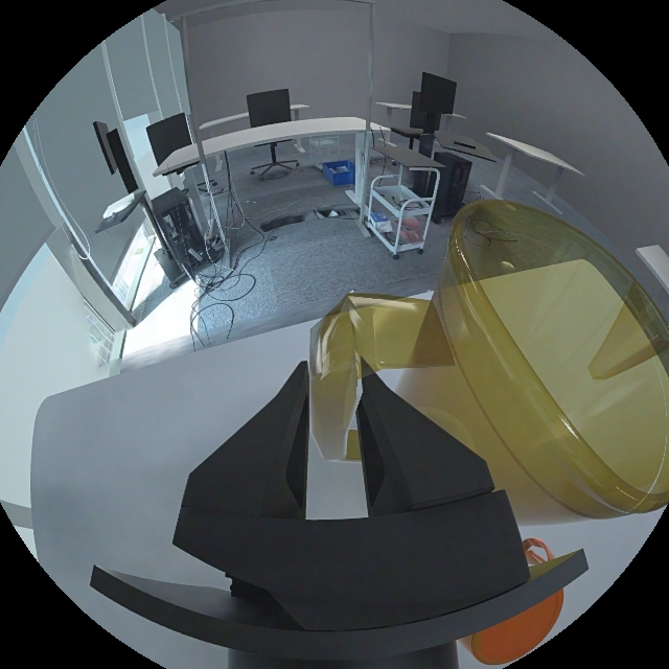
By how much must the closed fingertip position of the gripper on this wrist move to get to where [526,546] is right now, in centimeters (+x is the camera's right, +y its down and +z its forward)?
(16.6, 16.5, 0.5)

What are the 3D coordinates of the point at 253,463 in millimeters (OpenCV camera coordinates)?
(-18, 29, 50)

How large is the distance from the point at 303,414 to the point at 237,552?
0.231ft

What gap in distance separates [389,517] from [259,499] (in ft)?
0.080

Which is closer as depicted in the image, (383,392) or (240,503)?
(240,503)

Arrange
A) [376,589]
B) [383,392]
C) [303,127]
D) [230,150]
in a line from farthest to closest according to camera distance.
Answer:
[303,127]
[230,150]
[383,392]
[376,589]

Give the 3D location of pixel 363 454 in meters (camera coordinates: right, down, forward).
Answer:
(0.011, 0.047, 0.093)

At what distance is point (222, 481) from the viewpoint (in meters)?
0.044

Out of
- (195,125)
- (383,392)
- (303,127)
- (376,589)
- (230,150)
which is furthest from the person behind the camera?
(303,127)

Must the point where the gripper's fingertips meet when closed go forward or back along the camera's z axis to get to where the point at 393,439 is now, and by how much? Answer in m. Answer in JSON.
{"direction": "back", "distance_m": 0.062}

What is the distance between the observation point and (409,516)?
0.038 meters

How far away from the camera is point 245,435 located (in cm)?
6.0

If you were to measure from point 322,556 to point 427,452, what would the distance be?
30 mm

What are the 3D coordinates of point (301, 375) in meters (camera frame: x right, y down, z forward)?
(-0.013, 0.016, 0.097)

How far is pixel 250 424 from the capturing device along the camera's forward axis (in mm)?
65

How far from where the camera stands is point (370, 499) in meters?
0.082

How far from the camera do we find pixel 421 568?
0.030 meters

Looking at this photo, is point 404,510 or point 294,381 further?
point 294,381

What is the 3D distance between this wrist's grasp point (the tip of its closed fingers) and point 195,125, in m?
1.589

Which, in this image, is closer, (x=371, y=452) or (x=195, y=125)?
(x=371, y=452)

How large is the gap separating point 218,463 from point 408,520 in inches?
1.63

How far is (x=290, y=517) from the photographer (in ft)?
0.197

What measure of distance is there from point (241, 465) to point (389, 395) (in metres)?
0.046

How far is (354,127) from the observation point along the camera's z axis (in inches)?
53.85

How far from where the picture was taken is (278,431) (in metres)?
0.063

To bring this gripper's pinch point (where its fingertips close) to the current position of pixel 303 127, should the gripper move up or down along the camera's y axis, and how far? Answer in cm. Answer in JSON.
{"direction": "up", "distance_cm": 149.1}
